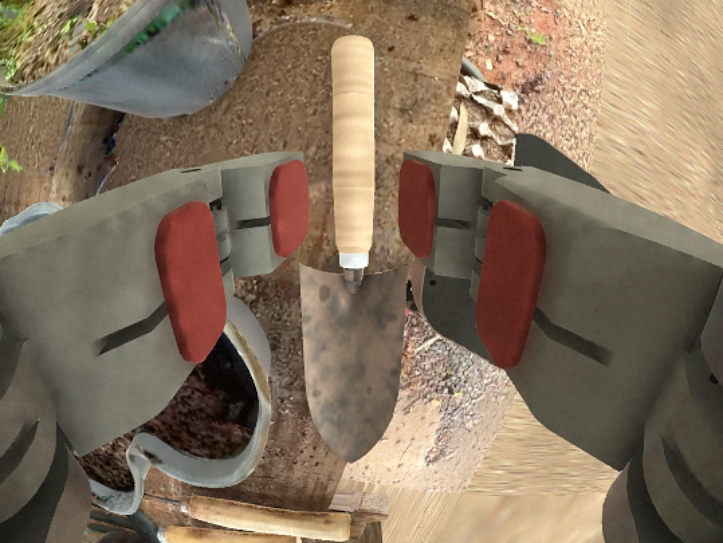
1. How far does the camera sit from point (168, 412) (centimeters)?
About 17.1 centimeters.
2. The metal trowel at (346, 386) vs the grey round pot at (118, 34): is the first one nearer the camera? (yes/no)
no
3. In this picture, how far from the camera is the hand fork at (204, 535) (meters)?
That's 0.226 meters.
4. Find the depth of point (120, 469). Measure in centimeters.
17.8 centimeters or so.
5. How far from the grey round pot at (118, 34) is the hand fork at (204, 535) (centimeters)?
The distance is about 33.9 centimeters.
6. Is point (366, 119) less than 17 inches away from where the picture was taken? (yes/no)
yes
